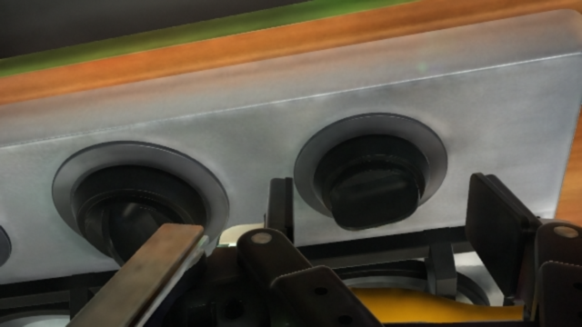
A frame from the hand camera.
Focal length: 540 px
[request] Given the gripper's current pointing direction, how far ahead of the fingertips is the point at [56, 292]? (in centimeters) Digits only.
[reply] 2.8
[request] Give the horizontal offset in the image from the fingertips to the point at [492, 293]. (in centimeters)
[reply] right 6.0
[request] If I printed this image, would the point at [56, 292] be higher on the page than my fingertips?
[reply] no
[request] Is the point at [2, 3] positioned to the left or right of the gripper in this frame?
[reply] left
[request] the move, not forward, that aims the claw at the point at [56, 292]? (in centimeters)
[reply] left 12.2 / down 5.4
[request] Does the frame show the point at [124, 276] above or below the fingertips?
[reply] below
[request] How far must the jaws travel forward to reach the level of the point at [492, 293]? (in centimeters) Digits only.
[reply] 4.1
